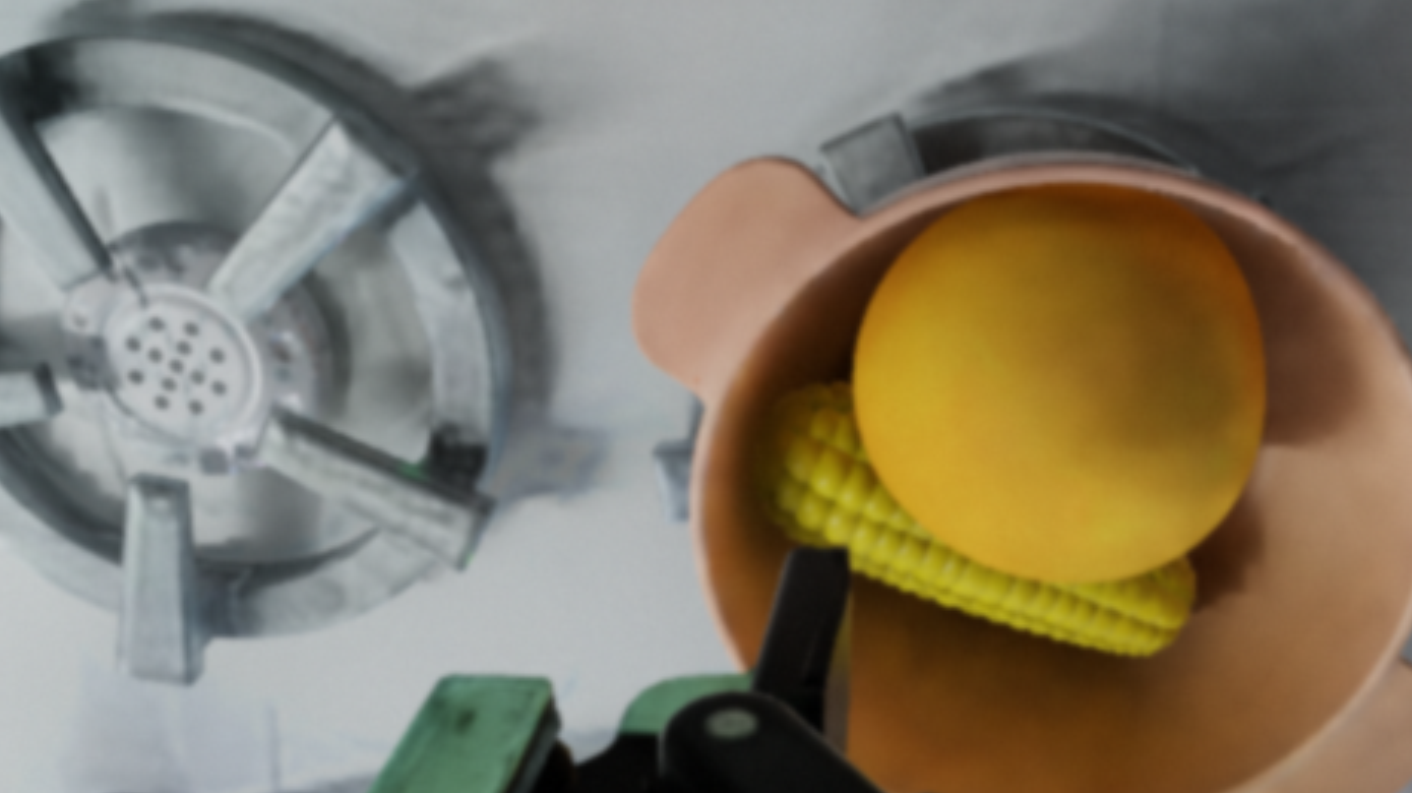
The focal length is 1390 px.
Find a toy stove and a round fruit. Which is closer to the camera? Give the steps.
Toy stove: pixel (154, 333), depth ≈ 28.5 cm
Round fruit: pixel (1053, 358), depth ≈ 19.6 cm
Depths: 19.6 < 28.5
Answer: round fruit
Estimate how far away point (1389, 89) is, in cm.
27.3
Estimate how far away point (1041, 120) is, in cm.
26.5
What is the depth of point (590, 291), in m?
0.292
